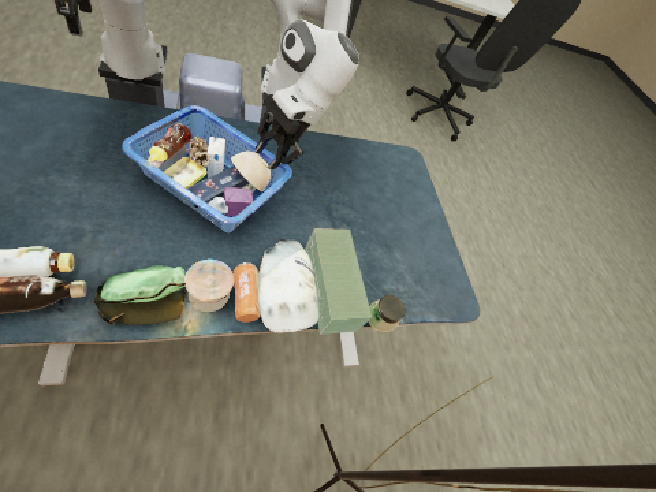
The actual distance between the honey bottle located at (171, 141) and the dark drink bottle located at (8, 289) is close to 45.0 cm.
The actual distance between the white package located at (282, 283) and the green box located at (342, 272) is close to 14.4 cm.
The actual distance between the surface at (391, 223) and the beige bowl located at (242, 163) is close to 49.0 cm.
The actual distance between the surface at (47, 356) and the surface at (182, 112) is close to 100.6 cm.
